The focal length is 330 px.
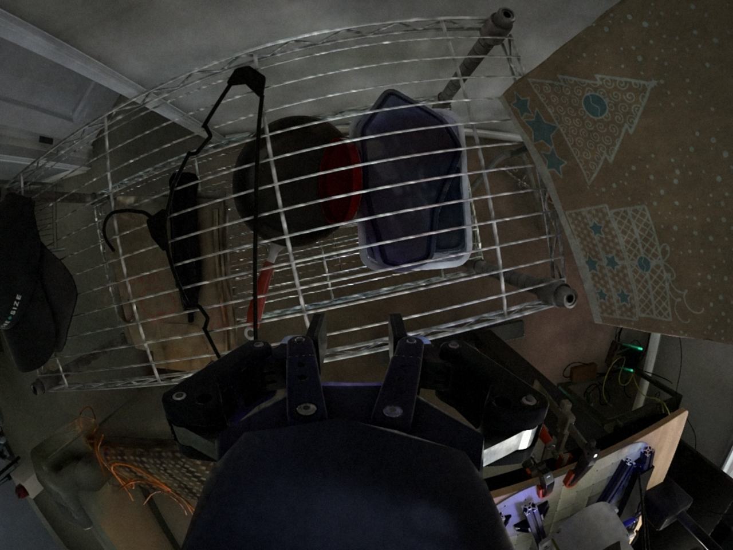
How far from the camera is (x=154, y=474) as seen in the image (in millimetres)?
825

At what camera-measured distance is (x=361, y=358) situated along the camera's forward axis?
1422 mm

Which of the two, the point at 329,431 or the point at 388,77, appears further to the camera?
the point at 388,77

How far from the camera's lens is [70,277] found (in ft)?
1.13

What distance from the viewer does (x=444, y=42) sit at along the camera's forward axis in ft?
1.86

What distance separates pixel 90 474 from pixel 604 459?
1539 millimetres

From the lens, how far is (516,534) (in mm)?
453

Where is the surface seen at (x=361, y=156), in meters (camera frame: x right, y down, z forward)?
(-0.008, -0.196, 0.517)

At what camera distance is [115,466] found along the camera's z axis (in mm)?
799

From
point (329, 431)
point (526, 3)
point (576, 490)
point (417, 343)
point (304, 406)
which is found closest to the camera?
point (329, 431)

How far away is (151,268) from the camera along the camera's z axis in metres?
0.63

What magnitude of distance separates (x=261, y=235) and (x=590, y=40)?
0.58 m

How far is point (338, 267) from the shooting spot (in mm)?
1360

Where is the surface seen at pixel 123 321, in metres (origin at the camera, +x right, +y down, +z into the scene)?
(-0.611, 0.118, 0.657)

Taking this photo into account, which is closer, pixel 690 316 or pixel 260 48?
pixel 690 316

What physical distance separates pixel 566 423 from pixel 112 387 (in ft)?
2.55

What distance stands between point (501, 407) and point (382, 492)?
66 mm
